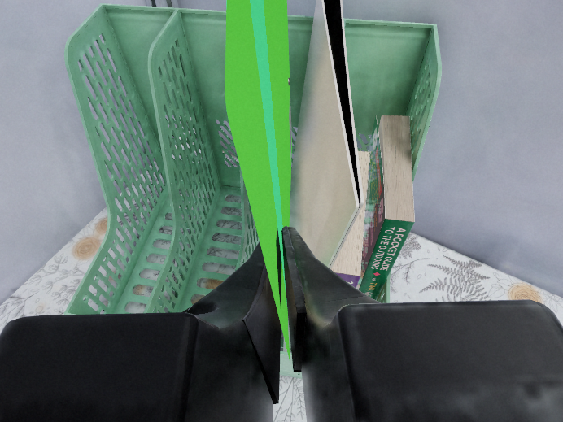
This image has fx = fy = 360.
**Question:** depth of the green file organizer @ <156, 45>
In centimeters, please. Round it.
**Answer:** Approximately 32 cm.

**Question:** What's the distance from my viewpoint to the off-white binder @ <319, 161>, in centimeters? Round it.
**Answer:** Approximately 26 cm.

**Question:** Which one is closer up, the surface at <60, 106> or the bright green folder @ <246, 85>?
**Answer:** The bright green folder @ <246, 85>.

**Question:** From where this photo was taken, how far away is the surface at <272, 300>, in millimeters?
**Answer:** Approximately 107 mm.

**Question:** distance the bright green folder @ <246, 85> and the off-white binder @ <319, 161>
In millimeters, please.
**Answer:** Approximately 216 mm.

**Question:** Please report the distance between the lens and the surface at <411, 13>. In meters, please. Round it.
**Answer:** Approximately 0.35 m.

